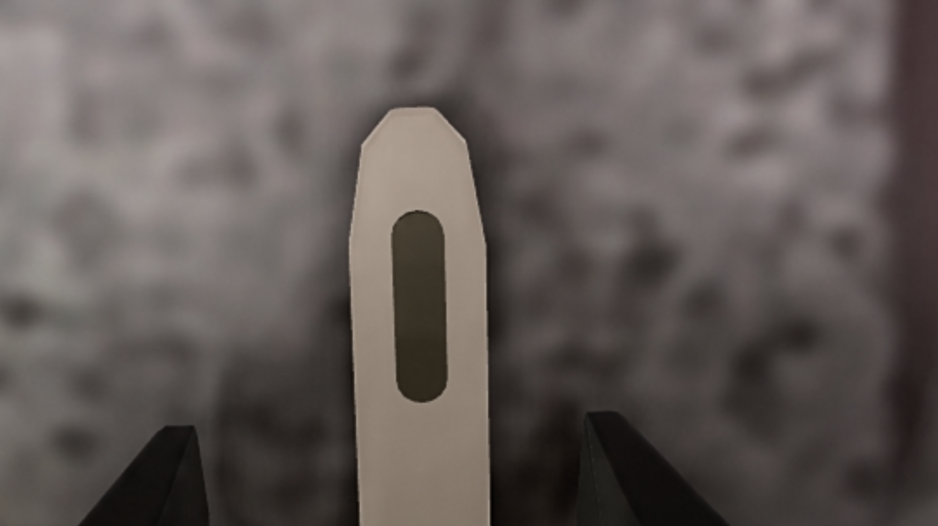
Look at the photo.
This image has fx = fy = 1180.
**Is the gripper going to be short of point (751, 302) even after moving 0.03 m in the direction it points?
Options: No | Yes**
No

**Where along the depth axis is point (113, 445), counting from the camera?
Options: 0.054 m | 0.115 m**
0.115 m

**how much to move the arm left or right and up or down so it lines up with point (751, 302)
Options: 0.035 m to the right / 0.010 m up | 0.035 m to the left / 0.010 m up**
0.035 m to the right / 0.010 m up

